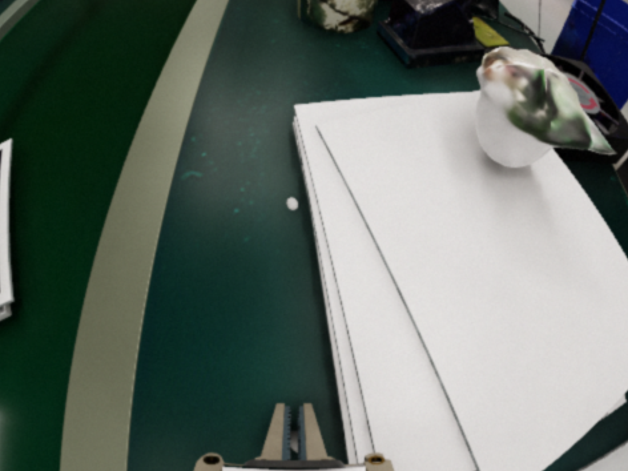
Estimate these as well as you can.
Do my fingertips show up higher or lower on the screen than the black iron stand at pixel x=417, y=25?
Lower
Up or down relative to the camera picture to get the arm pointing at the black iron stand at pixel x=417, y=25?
Up
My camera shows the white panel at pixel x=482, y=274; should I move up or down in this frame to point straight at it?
Up
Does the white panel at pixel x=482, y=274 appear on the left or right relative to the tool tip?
Right
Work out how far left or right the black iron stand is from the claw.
Right by 11.8 centimeters
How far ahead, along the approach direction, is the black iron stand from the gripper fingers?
11.6 centimeters
